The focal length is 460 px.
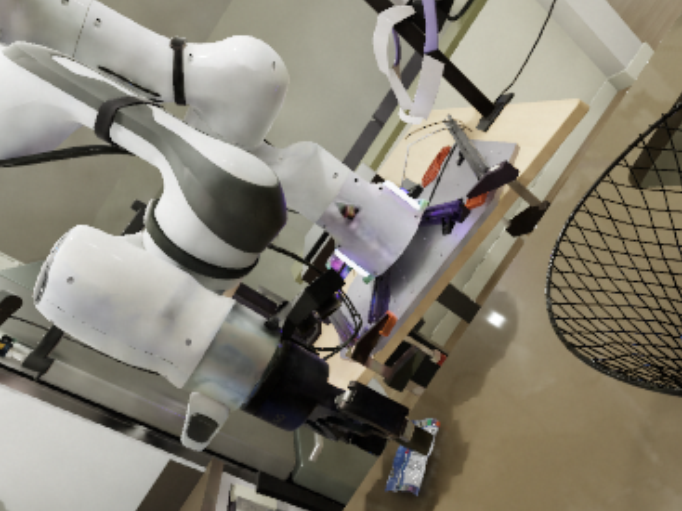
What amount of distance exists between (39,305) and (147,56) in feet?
1.405

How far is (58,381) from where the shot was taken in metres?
1.386

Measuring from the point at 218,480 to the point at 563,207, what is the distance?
125.8 cm

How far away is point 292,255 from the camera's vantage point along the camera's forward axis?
0.623 metres

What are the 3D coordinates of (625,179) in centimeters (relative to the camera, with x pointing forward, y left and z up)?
(41.9, -28.0, 6.9)

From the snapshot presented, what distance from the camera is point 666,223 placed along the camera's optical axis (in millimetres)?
335

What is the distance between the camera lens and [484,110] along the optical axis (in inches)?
38.79

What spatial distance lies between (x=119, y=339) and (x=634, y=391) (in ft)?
1.218

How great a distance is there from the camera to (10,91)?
1.473 ft

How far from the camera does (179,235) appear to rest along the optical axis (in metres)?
0.426

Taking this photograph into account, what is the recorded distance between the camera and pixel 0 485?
1.354 m

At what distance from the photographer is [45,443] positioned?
4.442ft

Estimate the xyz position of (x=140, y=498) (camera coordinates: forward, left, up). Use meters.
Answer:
(1.399, 0.578, -0.755)

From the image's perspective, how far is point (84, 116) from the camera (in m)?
0.442

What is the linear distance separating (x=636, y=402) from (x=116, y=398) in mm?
1455

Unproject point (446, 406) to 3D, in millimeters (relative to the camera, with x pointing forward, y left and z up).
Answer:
(454, -119, -164)
